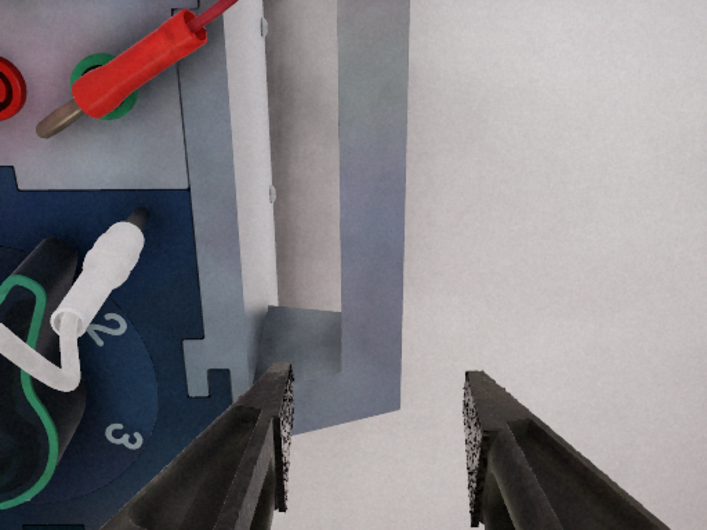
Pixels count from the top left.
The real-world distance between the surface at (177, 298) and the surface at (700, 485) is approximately 23.1 cm.
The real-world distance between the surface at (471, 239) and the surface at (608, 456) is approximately 10.8 cm.
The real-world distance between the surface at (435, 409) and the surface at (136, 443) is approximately 12.6 cm.
